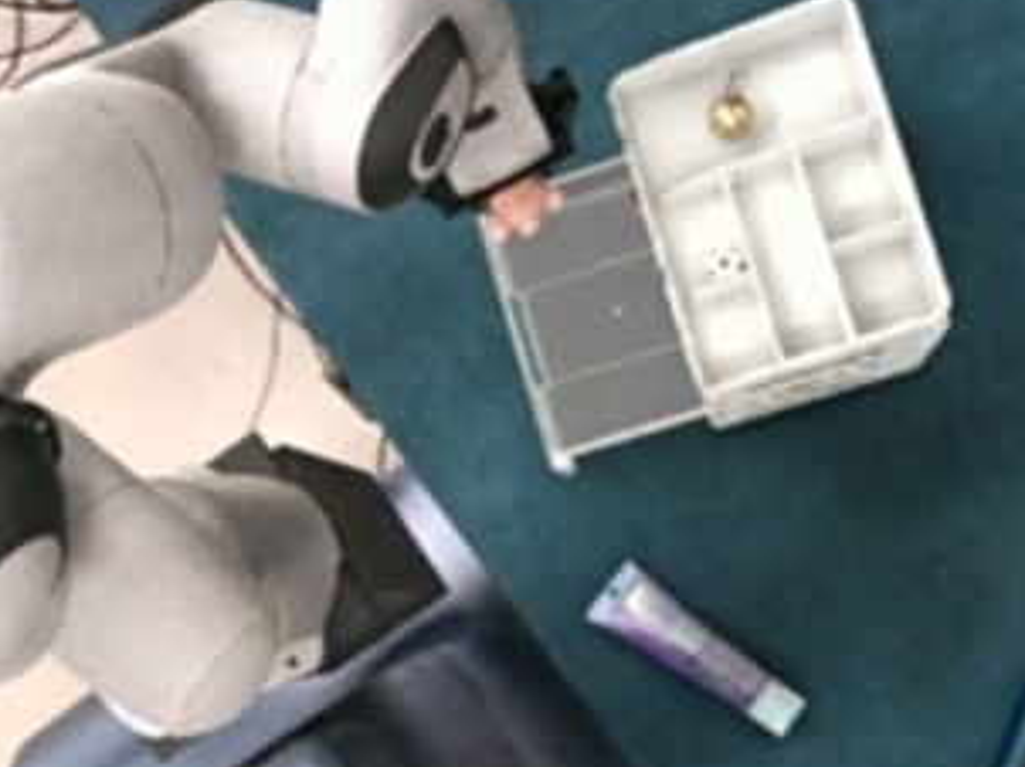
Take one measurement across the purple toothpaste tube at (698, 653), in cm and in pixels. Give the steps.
True span ≈ 13.7 cm
Opposite edges: (606, 587), (757, 695)
Span in pixels = sqrt((757 - 606)^2 + (695 - 587)^2) = 186 px
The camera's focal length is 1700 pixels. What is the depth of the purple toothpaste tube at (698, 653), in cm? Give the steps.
Depth = focal length * true span / span in pixels = 1700 * 13.7 / 186 = 125.2 cm
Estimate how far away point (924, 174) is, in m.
1.260
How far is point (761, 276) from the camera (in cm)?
108.3
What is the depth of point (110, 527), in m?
0.936
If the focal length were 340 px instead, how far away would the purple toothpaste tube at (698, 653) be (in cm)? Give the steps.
Depth = focal length * true span / span in pixels = 340 * 13.7 / 186 = 25.0 cm
